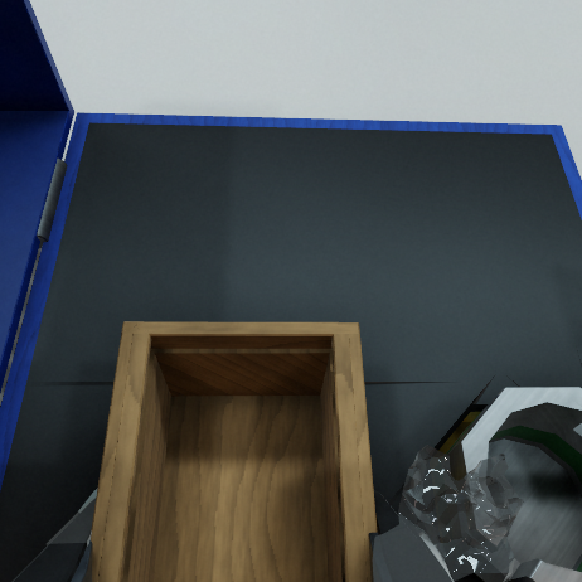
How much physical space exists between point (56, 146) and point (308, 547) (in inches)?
5.47

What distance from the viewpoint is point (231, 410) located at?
0.442ft

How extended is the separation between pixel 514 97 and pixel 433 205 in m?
0.135

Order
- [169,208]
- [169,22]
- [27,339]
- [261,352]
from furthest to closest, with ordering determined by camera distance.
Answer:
1. [169,22]
2. [169,208]
3. [27,339]
4. [261,352]

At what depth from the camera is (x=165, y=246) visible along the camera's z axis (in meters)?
0.168

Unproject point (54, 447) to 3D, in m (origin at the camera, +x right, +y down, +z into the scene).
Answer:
(-0.055, 0.037, 0.137)

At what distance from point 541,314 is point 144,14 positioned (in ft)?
0.824

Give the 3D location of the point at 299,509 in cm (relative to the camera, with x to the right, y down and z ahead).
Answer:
(0.2, 4.7, 12.4)

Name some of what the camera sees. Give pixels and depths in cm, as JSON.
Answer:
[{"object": "open box", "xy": [276, 552], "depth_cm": 12.0}]

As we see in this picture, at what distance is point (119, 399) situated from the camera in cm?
10.4

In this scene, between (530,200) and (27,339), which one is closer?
(27,339)

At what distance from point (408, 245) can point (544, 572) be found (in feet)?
0.305

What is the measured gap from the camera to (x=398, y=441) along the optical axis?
0.462 ft

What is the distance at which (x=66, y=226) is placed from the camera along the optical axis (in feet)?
0.559

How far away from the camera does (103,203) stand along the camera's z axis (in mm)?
175

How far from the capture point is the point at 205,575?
0.117 m

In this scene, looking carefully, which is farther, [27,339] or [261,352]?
[27,339]

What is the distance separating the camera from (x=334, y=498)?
10.7 cm
